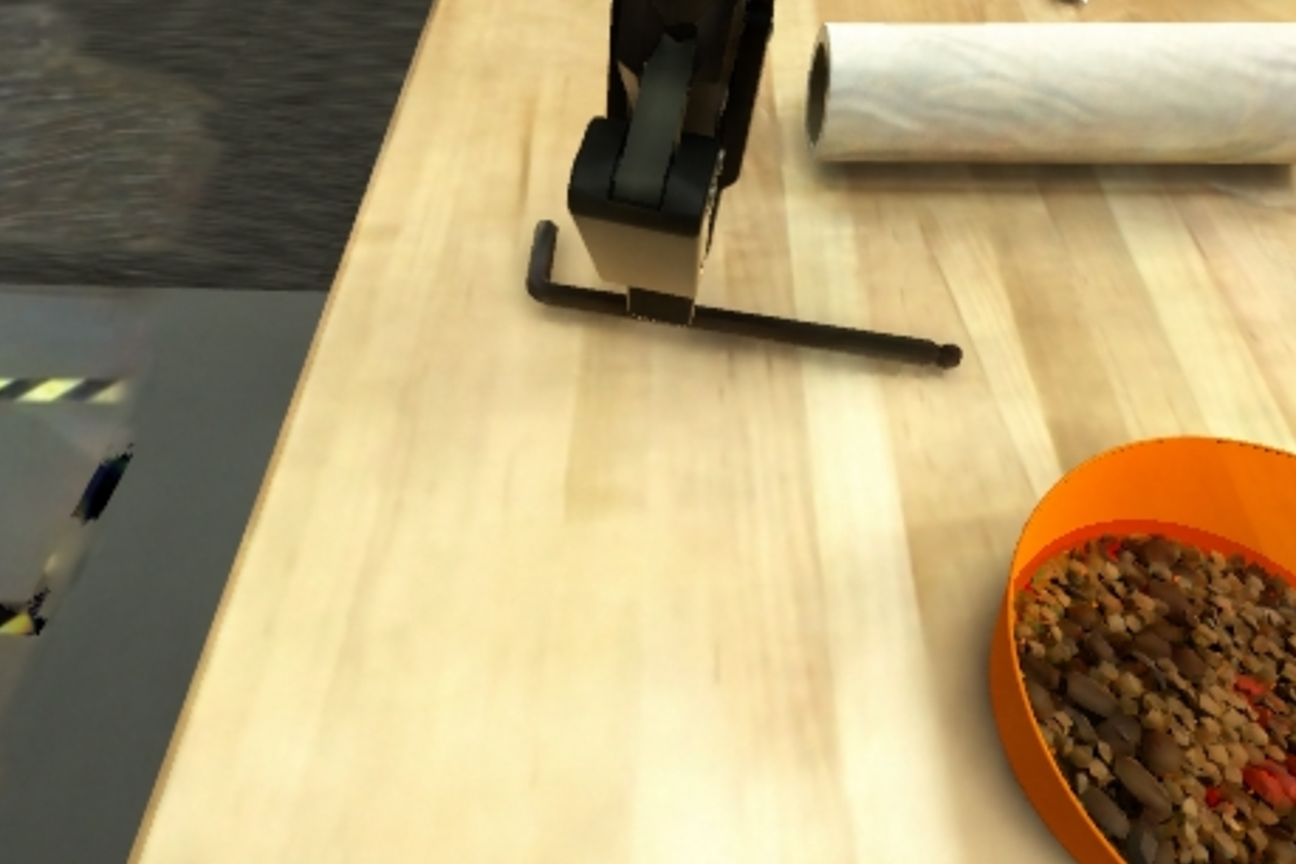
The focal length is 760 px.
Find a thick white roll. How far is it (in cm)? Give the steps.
Pixel: (1209, 88)
Edge pixels: (1089, 22), (1089, 163)
Apparent size = 163 - 22 = 141 px
Actual size ≈ 5.2 cm
Distance = focal length · actual size / apparent size = 760 · 5.2 / 141 = 28.0 cm
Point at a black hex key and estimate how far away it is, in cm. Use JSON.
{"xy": [888, 345], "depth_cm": 26.2}
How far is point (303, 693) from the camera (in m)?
0.208
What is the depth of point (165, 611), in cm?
122.0
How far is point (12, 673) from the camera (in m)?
1.169
